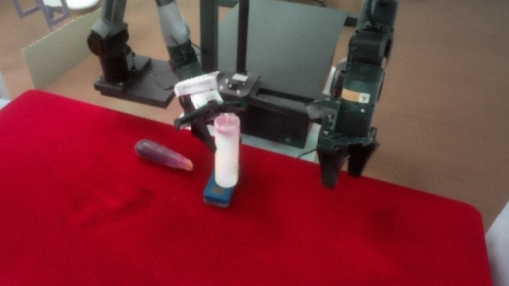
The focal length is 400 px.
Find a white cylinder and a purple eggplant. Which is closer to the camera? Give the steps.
White cylinder: at (232, 123), depth ≈ 77.6 cm
Purple eggplant: at (158, 153), depth ≈ 92.8 cm
Compare the depths: 77.6 < 92.8
Closer: white cylinder
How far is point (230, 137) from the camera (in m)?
0.768
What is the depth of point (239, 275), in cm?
72.0
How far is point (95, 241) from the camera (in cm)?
78.0
